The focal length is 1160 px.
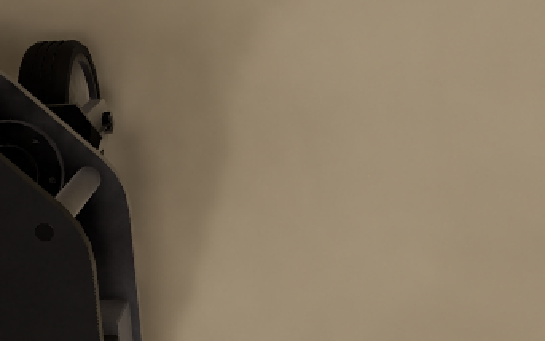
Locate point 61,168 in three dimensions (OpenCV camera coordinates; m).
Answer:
(-0.165, -0.002, 0.908)

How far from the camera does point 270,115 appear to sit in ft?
3.826

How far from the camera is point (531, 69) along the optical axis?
1.140 meters

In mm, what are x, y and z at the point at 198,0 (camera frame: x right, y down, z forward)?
(-73, -168, 1141)

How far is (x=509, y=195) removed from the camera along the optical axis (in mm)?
1173

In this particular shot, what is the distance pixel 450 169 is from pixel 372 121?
0.305ft

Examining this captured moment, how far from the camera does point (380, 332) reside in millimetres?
1218

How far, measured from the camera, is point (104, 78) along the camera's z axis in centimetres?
116.6

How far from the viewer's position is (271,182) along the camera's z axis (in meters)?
1.184

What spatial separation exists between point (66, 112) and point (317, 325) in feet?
1.269

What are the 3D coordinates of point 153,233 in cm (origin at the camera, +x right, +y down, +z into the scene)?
(-12.3, 6.5, 120.4)

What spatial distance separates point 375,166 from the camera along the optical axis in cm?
117.3

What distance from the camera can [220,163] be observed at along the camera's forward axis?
3.876 feet

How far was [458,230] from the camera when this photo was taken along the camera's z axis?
1.185 meters

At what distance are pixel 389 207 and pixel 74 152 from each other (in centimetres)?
38.9
